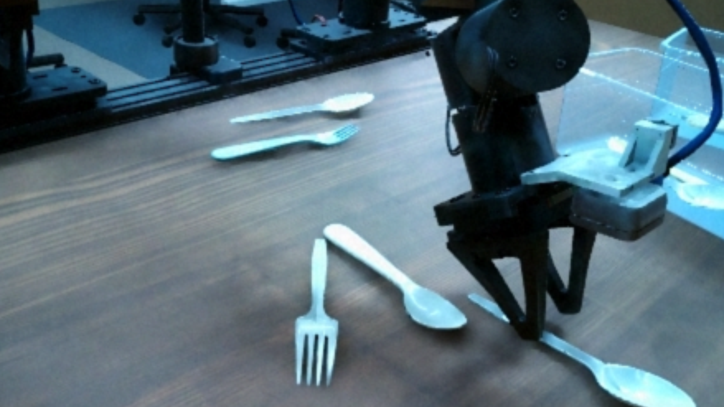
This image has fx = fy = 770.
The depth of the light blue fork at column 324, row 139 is 31 in.
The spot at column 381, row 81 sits 38 in from the camera.
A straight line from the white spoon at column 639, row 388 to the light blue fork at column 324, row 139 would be 16 in long.
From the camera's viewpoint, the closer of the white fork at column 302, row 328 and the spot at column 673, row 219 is the white fork at column 302, row 328.
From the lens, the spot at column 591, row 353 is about 20 in away.
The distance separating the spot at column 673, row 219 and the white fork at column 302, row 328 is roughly 15 in.
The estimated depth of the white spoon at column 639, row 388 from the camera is 19 in.
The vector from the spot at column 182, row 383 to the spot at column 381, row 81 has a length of 23 in.
